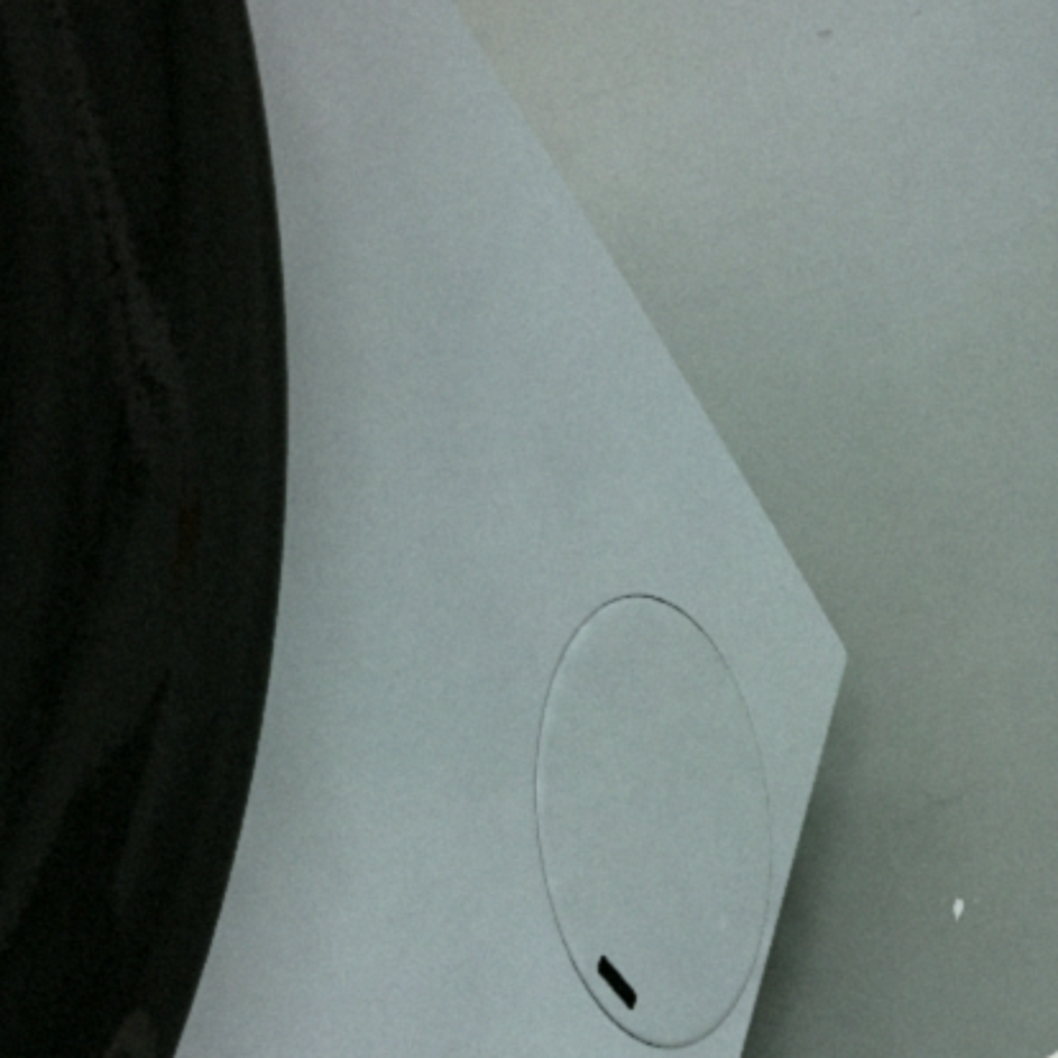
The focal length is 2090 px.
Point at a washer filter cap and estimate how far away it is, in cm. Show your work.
Location: (665, 916)
Opposite edges: (637, 598), (669, 1045)
Apparent size = sqrt((669 - 637)^2 + (1045 - 598)^2) = 448 px
Actual size: about 10.8 cm
Depth = focal length * actual size / apparent size = 2090 * 10.8 / 448 = 50.4 cm
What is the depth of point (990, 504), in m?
0.674
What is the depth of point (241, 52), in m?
0.329
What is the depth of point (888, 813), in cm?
60.6
